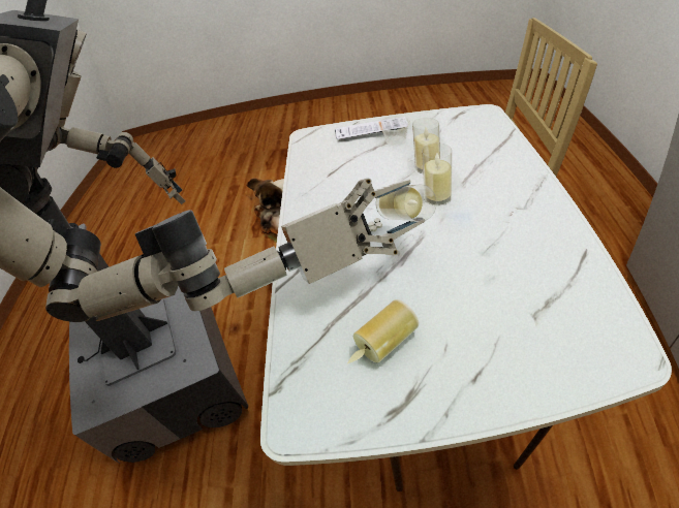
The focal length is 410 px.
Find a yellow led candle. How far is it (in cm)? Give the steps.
Pixel: (375, 340)
Endpoints: (349, 363), (411, 308)
Apparent size = √((411 - 349)² + (363 - 308)²) = 83 px
Real size ≈ 10.4 cm
Depth = focal length × real size / apparent size = 410 × 10.4 / 83 = 51.4 cm
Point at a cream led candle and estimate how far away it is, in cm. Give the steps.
Pixel: (400, 204)
Endpoints: (406, 185), (406, 220)
Apparent size = 220 - 185 = 35 px
Real size ≈ 4.9 cm
Depth = focal length × real size / apparent size = 410 × 4.9 / 35 = 57.4 cm
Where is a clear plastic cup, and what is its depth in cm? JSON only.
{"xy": [391, 124], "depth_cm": 91.7}
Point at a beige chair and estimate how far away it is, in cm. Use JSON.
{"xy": [566, 112], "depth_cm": 112.2}
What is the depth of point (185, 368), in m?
1.056
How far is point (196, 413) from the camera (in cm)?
109.3
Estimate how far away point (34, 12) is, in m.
0.562
